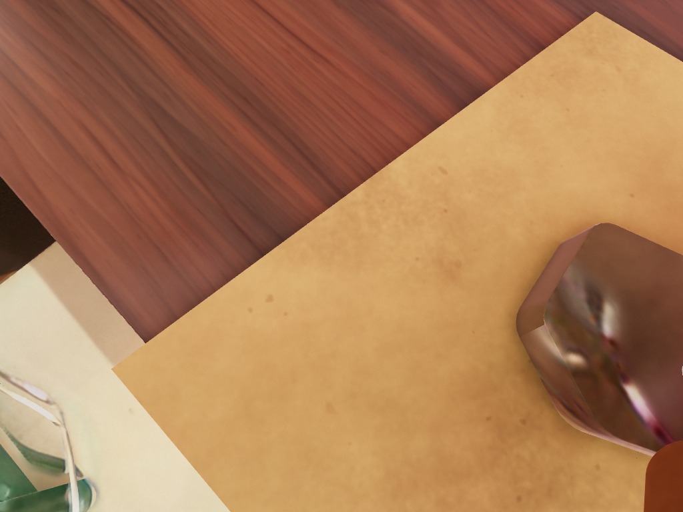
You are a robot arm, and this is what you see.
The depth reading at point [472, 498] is 117 mm.
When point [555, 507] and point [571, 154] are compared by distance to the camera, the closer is point [555, 507].
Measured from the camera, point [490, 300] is 134 mm away.
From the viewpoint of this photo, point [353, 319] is 130 mm away.
